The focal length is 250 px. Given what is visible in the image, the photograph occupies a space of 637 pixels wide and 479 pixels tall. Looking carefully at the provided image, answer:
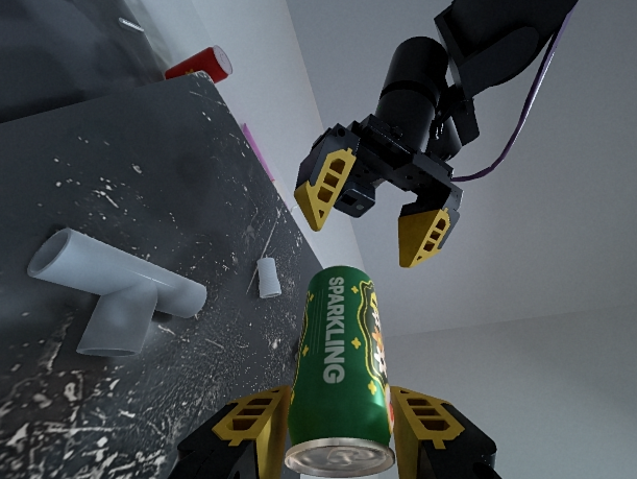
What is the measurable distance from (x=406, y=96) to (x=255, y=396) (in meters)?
0.249

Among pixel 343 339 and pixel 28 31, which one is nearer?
pixel 343 339

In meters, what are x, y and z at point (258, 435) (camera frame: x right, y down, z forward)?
(-0.021, 0.072, 0.090)

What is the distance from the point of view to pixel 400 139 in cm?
20.4

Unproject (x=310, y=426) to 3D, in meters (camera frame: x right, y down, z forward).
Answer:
(-0.002, 0.085, 0.109)

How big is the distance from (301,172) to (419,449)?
0.192 m

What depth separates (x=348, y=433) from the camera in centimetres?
10.2

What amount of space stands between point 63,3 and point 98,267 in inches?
18.49

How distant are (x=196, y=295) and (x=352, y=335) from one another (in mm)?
158

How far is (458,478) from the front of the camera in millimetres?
66

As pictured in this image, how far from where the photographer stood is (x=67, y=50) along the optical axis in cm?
40.3

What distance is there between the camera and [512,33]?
0.571 feet

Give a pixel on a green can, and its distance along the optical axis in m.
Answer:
(356, 420), 0.105 m

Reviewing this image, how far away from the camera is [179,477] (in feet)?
0.238

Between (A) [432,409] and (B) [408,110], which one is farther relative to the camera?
(B) [408,110]

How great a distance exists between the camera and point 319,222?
193 mm

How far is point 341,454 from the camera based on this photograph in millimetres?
108

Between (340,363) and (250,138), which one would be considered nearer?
(340,363)
